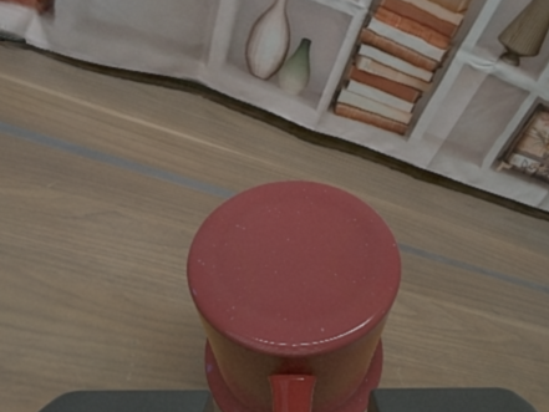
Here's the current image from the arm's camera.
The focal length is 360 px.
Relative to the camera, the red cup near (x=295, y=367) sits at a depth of 12.1 centimetres.
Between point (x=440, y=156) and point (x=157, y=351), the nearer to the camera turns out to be point (x=157, y=351).
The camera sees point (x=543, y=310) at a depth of 44.5 centimetres.
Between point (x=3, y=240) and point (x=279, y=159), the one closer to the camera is point (x=3, y=240).
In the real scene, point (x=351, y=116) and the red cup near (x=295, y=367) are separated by 50.0 centimetres, point to point.
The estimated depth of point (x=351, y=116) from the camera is 56.5 centimetres.
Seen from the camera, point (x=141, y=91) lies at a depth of 54.7 centimetres.
